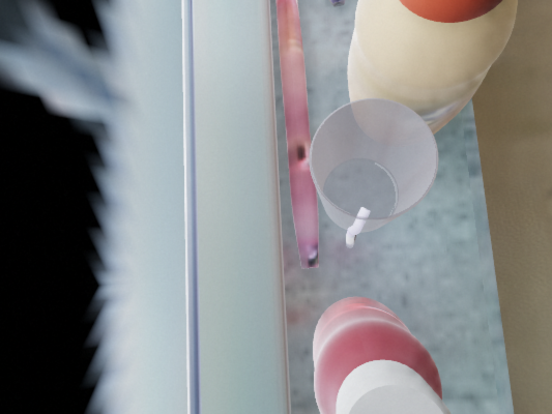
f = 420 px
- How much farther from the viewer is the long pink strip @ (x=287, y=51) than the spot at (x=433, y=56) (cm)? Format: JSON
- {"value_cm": 10.4}
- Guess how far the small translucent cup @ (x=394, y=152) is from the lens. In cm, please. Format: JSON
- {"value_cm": 21.8}
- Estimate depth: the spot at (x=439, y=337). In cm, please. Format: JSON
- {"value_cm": 22.9}
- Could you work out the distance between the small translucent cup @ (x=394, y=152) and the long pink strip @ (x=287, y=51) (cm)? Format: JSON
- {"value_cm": 9.0}
